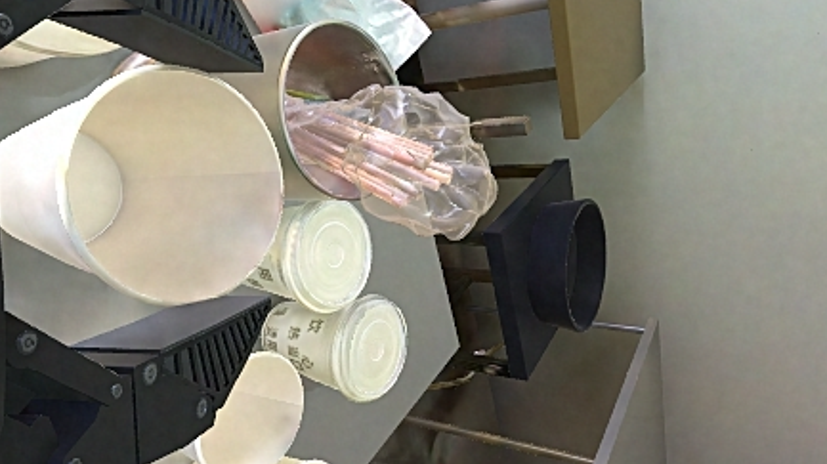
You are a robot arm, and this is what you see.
gripper-frame in-plane end effector move to the pink straws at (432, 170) (cm) = 6.2 to the right, 0.7 up
remaining stroke from fingertips to the pink straws (cm) = 7.5
